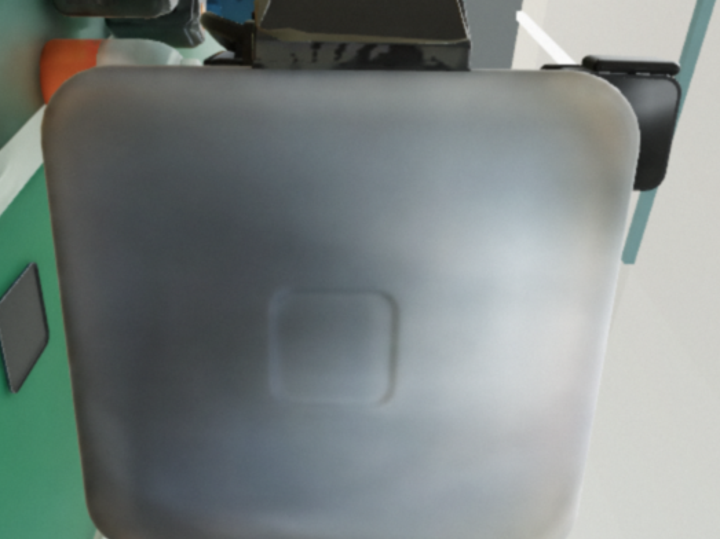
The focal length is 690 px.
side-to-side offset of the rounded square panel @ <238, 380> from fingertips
Should be 1.3 cm left.
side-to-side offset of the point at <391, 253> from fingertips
Should be 0.7 cm right.
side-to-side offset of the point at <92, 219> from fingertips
Should be 3.1 cm left.
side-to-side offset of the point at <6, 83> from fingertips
Should be 20.8 cm left.
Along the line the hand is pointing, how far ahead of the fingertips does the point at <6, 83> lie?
39.8 cm or so.
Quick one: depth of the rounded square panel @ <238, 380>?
The rounded square panel @ <238, 380> sits about 9.5 cm away.
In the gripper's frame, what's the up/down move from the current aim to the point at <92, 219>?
About 2.1 cm up.
